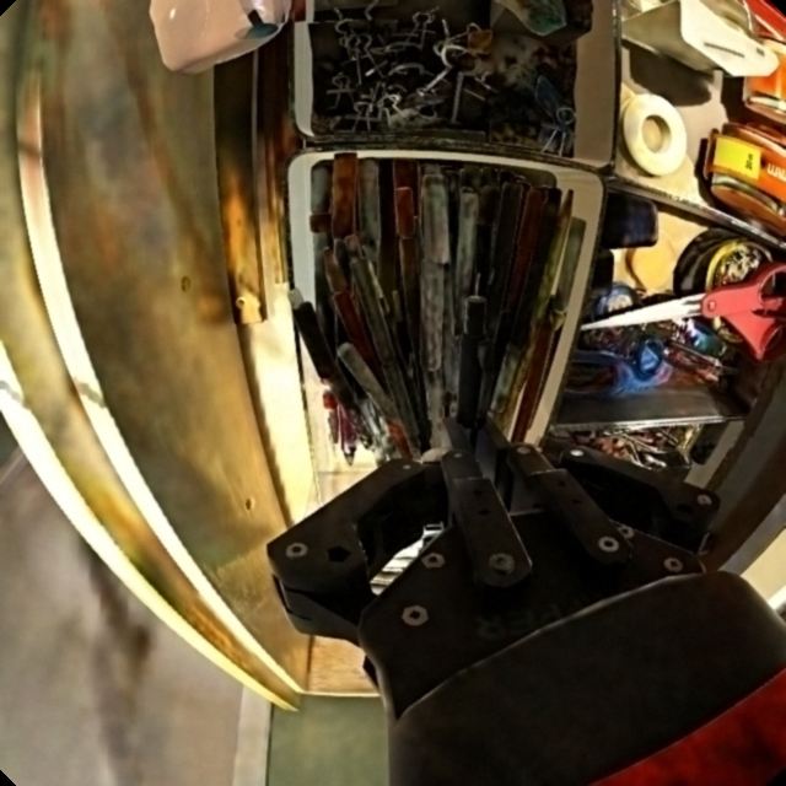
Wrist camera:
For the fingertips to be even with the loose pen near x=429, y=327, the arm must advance 3.5cm.
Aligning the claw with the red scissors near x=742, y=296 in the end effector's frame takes 20.1cm right and 8.1cm up.
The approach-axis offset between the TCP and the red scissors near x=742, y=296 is 1.9cm.
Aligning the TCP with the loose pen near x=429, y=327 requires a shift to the left.
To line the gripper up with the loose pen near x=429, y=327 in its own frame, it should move 1.4cm left and 4.5cm up.
